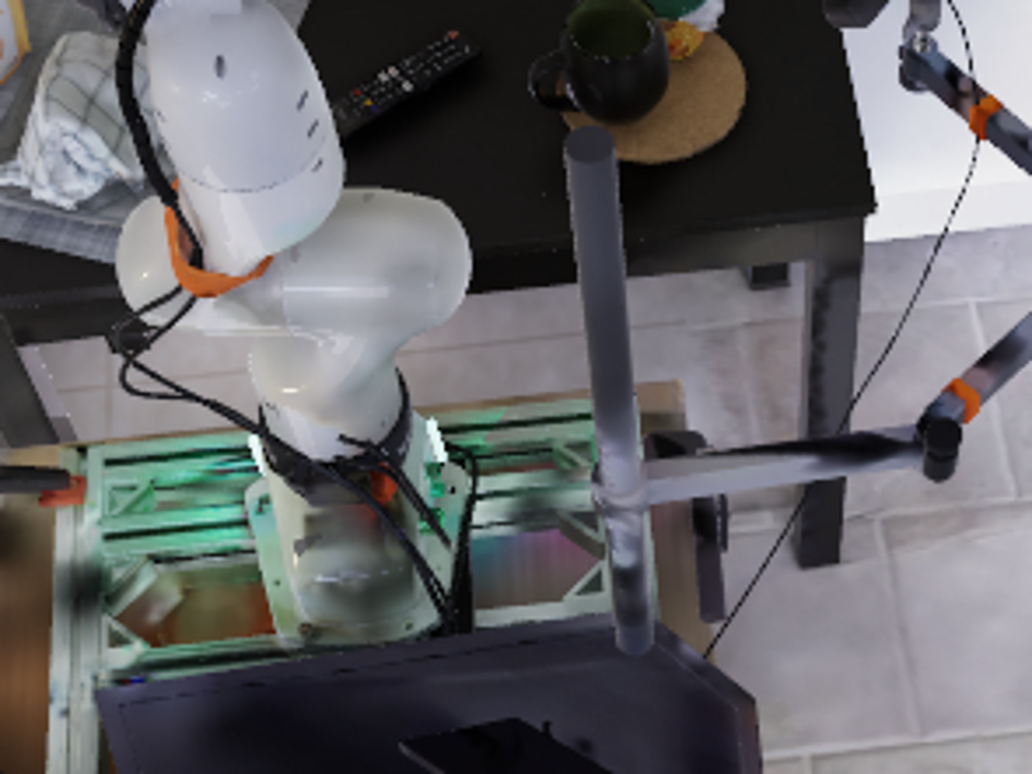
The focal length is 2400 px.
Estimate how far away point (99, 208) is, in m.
2.254
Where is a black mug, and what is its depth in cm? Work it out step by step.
Location: (606, 75)
Endpoints: (577, 112), (649, 3)
Apparent size = √((649 - 577)² + (112 - 3)²) = 131 px
Physical size ≈ 12.4 cm
Distance = focal length · physical size / apparent size = 2400 · 12.4 / 131 = 227.2 cm
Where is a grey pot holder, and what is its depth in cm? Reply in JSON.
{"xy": [1, 148], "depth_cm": 228.5}
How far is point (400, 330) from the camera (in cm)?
177.4
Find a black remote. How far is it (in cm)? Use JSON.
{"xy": [439, 68], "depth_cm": 234.0}
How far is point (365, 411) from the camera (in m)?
1.881
